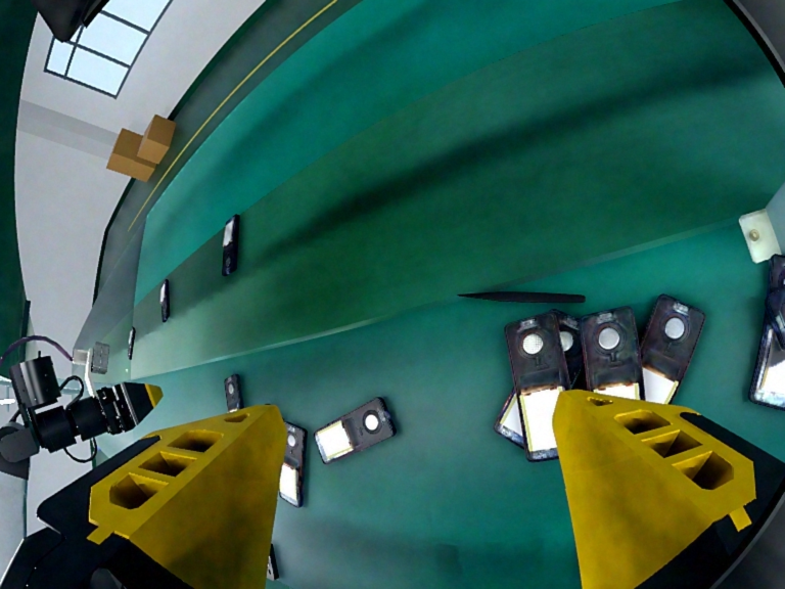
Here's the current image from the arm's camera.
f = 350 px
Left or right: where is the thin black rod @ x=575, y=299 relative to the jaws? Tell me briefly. Right.
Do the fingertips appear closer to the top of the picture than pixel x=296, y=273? No.
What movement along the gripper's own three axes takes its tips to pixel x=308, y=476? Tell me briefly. Pixel x=308, y=476 is 5.0in to the left, 13.2in down and 7.5in forward.
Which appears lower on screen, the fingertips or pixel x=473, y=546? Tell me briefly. Pixel x=473, y=546 is lower in the photo.
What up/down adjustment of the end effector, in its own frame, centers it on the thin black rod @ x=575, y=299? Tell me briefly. The gripper should go 2.1in down.
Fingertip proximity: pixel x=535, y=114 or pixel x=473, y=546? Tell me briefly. Pixel x=473, y=546 is nearer.
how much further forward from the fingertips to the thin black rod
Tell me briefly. Around 7.0in to go.
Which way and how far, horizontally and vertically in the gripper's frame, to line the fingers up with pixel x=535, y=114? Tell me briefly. Shift 5.2in to the right and 3.9in up.
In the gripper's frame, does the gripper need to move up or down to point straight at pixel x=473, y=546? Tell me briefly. You'd move down.
